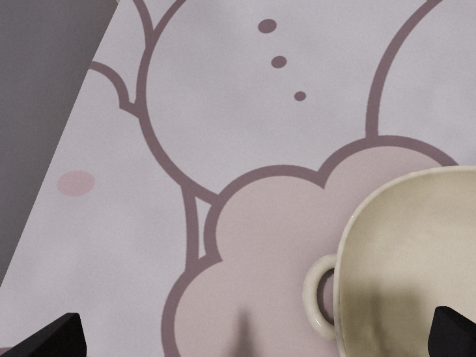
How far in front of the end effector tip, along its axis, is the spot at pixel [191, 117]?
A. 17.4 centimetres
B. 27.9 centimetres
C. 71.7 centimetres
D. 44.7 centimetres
B
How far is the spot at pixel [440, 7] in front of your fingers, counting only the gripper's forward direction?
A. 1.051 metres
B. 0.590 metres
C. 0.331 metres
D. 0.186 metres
C
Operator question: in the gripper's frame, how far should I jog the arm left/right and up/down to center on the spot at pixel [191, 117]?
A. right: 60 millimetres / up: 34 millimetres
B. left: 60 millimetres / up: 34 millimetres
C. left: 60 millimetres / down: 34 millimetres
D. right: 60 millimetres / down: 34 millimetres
C
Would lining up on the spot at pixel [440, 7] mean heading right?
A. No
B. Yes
B
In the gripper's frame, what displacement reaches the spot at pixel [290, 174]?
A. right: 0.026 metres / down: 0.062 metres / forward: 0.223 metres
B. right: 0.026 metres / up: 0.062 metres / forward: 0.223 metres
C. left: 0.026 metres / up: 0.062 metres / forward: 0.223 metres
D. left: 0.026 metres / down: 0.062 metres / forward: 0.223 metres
A
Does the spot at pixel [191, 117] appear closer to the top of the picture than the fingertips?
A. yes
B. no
A
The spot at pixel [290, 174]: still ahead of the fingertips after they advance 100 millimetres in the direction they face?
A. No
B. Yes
B
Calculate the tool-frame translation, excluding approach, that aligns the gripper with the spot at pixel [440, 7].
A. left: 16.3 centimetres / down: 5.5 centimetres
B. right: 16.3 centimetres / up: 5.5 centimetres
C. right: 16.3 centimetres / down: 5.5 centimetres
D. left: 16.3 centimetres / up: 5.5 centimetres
B
